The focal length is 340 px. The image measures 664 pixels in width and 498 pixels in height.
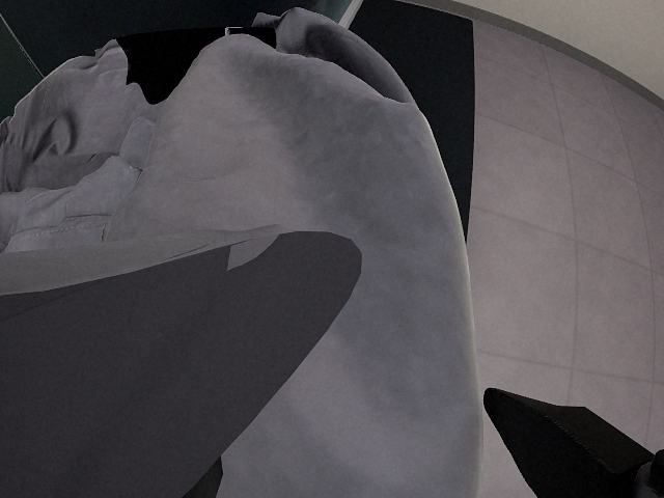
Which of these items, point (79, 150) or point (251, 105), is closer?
point (251, 105)

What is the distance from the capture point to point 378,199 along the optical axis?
0.353ft

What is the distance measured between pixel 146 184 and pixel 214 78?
0.266ft

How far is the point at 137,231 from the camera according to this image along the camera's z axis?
10.1 cm

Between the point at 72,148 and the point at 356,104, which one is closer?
the point at 356,104

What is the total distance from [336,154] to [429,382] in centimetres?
8.2

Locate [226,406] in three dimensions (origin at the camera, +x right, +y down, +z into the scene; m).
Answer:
(-0.007, 0.010, 0.019)

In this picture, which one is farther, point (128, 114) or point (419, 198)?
point (128, 114)

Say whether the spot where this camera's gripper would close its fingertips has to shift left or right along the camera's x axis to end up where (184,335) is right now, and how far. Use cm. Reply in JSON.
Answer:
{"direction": "left", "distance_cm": 3.3}

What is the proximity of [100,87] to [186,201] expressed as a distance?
0.501 feet

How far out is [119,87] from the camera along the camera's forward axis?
172 millimetres

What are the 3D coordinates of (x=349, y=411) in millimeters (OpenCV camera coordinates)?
(4, 40, 78)

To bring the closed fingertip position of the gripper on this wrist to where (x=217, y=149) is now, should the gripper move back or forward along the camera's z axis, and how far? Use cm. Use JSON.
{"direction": "forward", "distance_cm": 3.3}

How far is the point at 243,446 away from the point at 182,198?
3.13 inches

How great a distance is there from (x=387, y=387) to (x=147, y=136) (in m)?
0.178

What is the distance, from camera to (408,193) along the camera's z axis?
0.342 feet

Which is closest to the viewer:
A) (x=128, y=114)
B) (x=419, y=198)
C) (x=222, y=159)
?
(x=419, y=198)

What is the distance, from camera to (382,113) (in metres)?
0.112

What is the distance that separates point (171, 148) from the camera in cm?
12.7

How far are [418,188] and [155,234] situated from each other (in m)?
0.085

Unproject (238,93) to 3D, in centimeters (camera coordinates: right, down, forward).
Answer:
(-4.7, -7.8, 15.5)

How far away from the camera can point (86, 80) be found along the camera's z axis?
173mm

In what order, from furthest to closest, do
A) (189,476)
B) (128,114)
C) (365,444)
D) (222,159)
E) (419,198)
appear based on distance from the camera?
1. (128,114)
2. (222,159)
3. (419,198)
4. (365,444)
5. (189,476)

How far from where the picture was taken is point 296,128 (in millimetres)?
134

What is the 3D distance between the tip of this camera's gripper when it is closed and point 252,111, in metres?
0.129

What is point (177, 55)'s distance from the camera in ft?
0.579

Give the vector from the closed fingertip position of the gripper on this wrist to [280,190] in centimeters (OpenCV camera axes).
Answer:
(-2.8, -6.7, 1.7)
